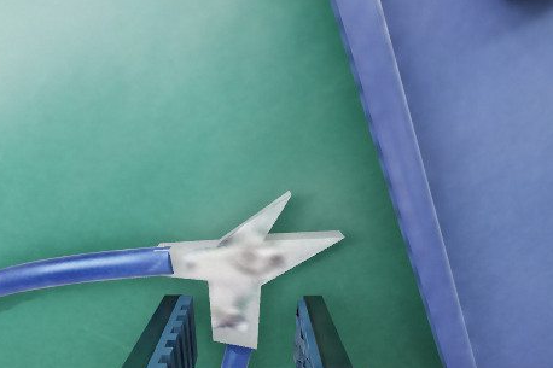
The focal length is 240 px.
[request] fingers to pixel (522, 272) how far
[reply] 9.5 centimetres
